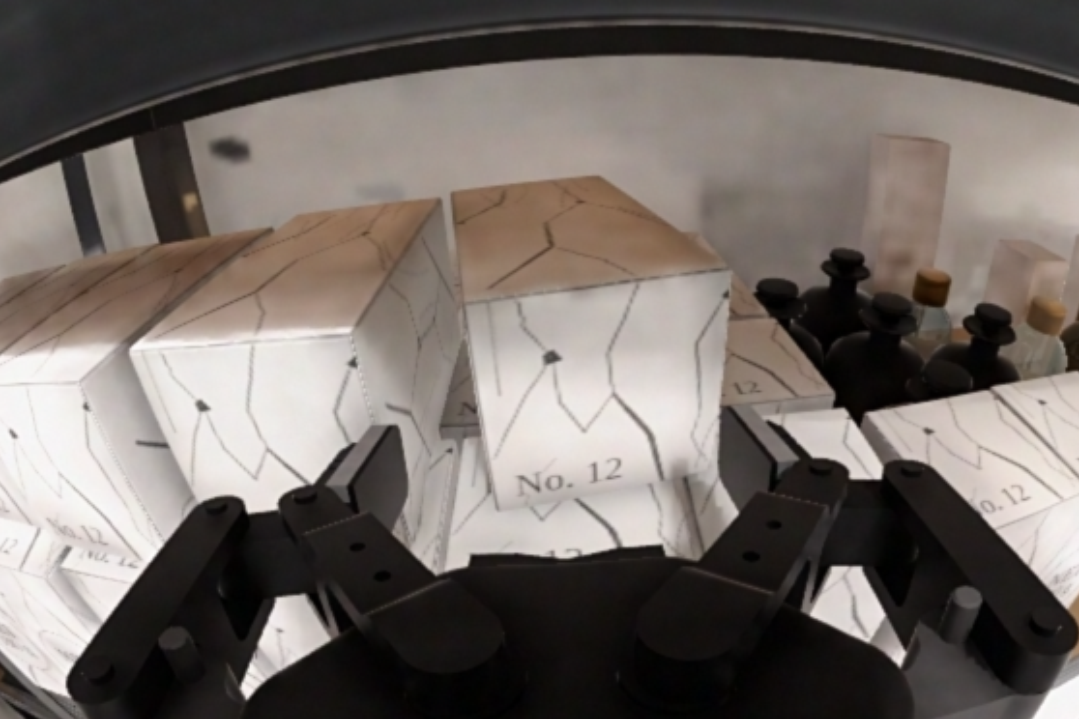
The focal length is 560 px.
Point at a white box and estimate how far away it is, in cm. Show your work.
Location: (610, 352)
Opposite edges: (470, 352), (726, 320)
Size in pixels = sqrt((726 - 470)^2 + (352 - 320)^2) = 258 px
True size: about 7.5 cm
Distance from the camera = focal length * true size / size in pixels = 560 * 7.5 / 258 = 16.3 cm
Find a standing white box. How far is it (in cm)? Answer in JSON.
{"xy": [2, 544], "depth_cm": 14.5}
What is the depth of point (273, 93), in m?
0.427
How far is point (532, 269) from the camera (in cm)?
16.1
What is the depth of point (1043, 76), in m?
0.403
